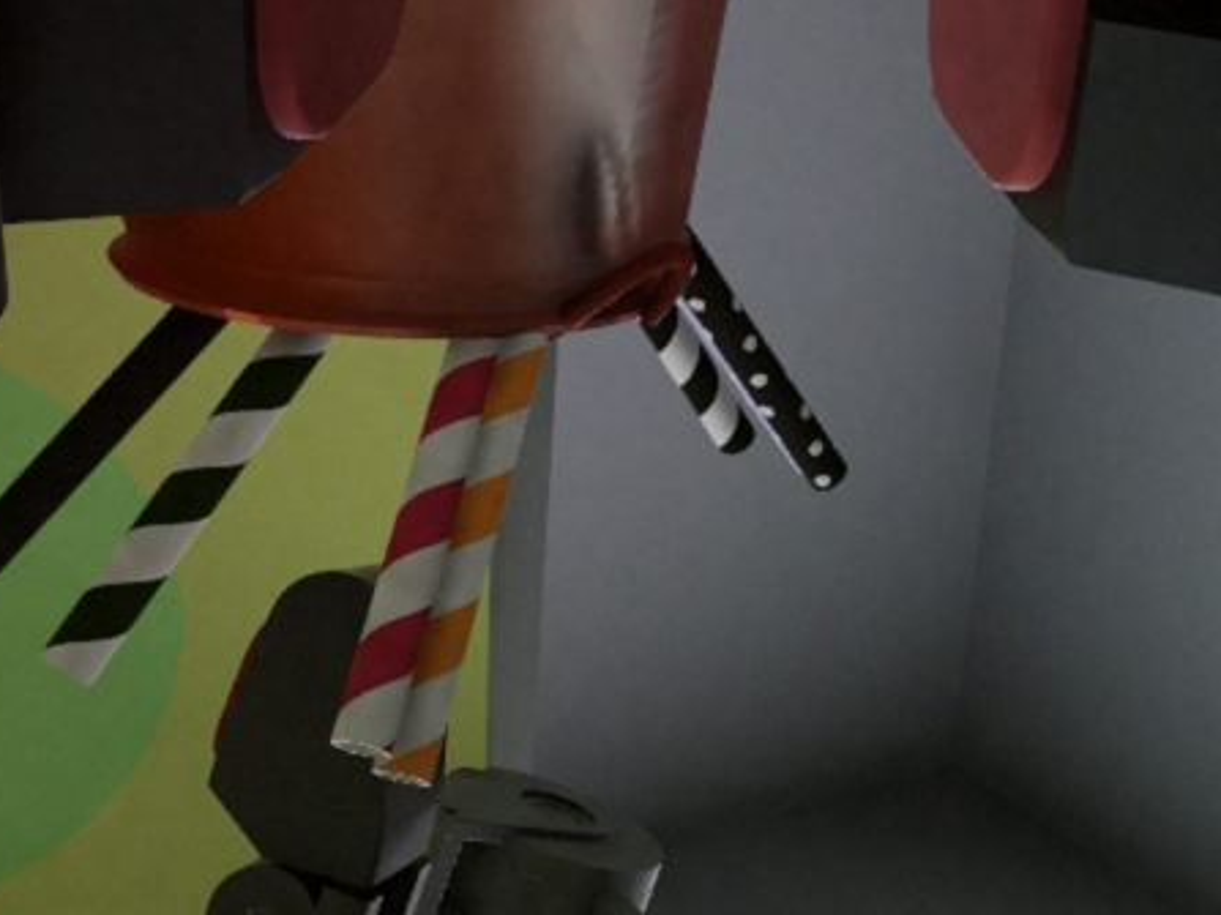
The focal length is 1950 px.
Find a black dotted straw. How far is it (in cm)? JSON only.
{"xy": [733, 337], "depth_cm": 38.4}
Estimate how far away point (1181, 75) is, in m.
0.127
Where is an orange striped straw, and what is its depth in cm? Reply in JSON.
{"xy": [482, 523], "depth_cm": 30.1}
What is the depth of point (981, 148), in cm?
14.3
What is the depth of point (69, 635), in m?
0.297
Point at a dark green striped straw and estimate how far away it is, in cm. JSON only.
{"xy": [132, 561], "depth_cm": 30.0}
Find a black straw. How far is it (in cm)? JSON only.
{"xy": [83, 435], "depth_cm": 33.6}
